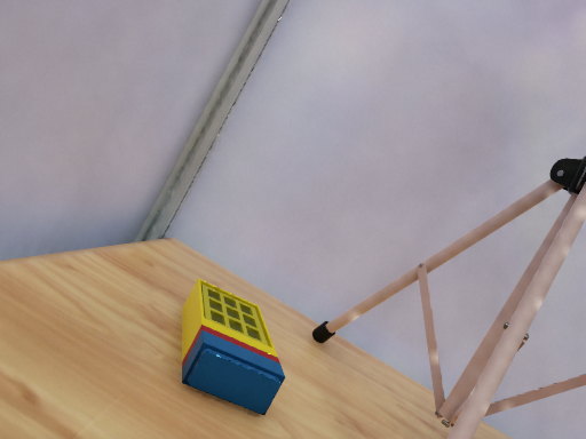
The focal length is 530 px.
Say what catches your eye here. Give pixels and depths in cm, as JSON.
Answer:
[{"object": "pink tripod stand", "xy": [478, 373], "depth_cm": 44.8}]

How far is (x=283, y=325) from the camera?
23.76 inches

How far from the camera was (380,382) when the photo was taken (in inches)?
23.30

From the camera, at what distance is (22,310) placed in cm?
33.7

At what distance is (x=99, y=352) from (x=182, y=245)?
1.230 feet

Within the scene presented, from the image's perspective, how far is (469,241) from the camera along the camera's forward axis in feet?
1.651

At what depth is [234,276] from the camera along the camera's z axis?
0.696 m

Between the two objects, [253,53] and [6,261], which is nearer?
[6,261]

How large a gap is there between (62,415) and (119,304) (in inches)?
6.47

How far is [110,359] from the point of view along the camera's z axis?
1.105 feet

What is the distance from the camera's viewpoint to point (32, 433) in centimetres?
24.1

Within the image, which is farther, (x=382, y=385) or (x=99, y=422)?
(x=382, y=385)

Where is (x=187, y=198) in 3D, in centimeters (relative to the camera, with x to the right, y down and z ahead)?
(-14.7, -2.9, 74.1)

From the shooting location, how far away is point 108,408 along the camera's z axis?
0.943ft

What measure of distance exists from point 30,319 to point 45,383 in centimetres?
6.6

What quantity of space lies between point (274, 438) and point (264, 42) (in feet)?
1.692

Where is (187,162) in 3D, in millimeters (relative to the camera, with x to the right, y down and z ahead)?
(-143, -77, 723)

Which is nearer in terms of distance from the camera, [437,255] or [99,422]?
[99,422]
